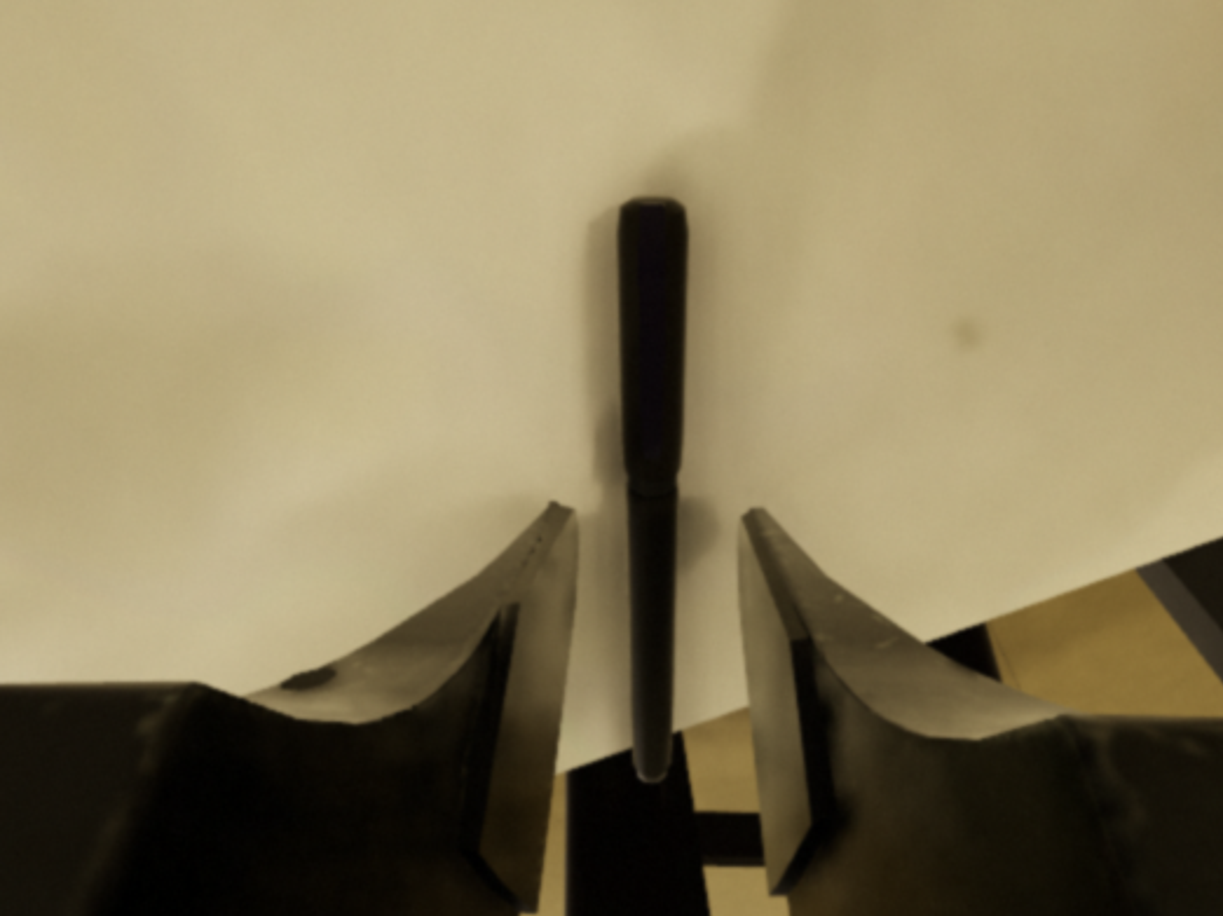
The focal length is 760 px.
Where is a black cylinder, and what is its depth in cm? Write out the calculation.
Pixel: (643, 436)
Opposite edges: (652, 195), (652, 482)
Apparent span = 482 - 195 = 287 px
Actual span ≈ 5.0 cm
Distance from the camera = focal length * actual span / apparent span = 760 * 5.0 / 287 = 13.2 cm
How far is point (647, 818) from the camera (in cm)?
45.2
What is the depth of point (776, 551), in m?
0.117
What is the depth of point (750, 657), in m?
0.130
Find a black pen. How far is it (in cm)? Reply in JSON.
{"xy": [647, 685], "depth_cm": 17.4}
